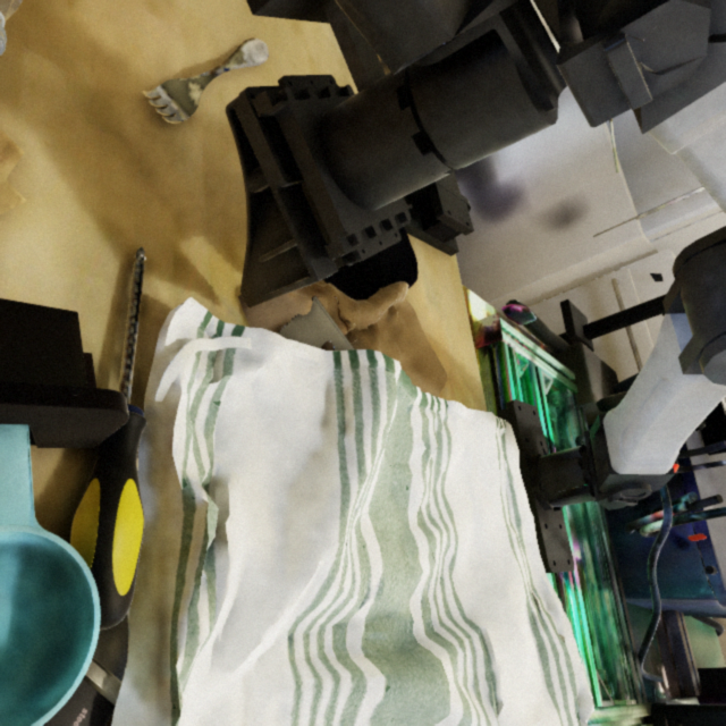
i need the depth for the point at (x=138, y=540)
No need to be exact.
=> 27 cm.
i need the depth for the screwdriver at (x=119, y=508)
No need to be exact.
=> 26 cm.
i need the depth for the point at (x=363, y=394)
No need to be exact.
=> 40 cm.
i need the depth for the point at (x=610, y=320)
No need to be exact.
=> 113 cm.
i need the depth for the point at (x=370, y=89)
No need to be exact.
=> 29 cm.
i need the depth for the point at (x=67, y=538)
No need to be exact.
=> 27 cm.
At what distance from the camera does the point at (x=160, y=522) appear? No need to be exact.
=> 30 cm.
